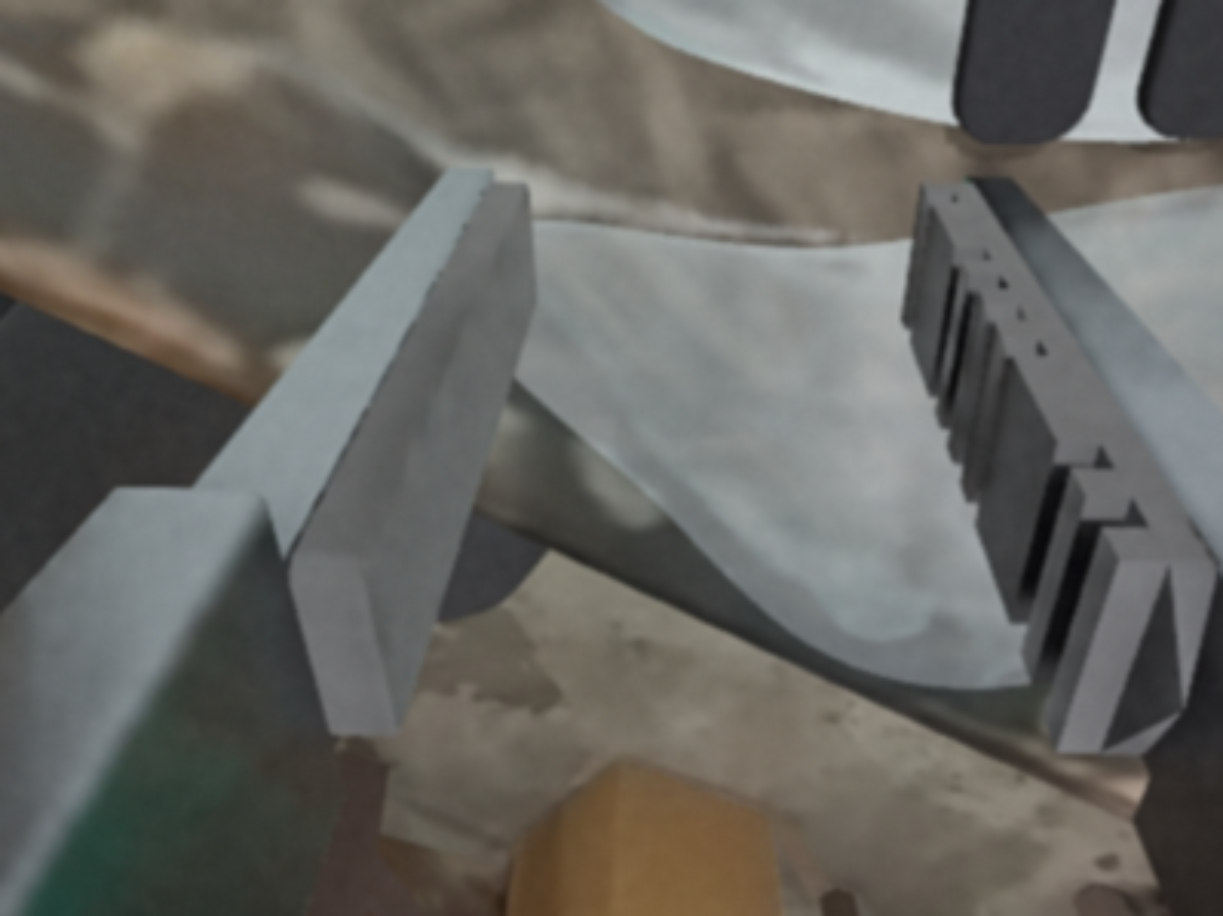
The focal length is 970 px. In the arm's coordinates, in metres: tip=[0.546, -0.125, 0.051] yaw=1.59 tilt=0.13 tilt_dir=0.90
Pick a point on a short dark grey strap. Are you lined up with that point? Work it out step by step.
Short dark grey strap: at (1037, 19)
Where the gripper would land: (679, 46)
Offset right in the image ≈ 0.041 m
Offset up in the image ≈ 0.005 m
Image right, in the arm's axes = (cos(yaw), sin(yaw)) = (cos(1.59), sin(1.59)) = (-0.019, 1.000)
Image up, in the arm's axes = (-sin(yaw), cos(yaw)) = (-1.000, -0.019)
Move = offset right × image right + offset up × image up = 0.041 × (-0.019, 1.000) + 0.005 × (-1.000, -0.019) = (-0.006, 0.041) m
Target = tip + move = (0.546, -0.125) + (-0.006, 0.041) = (0.540, -0.084) m
Length of the move = √((-0.006)² + 0.041²) = 0.041 m
Lined up (within 0.02 m)? 0.041 ≥ 0.02, so no
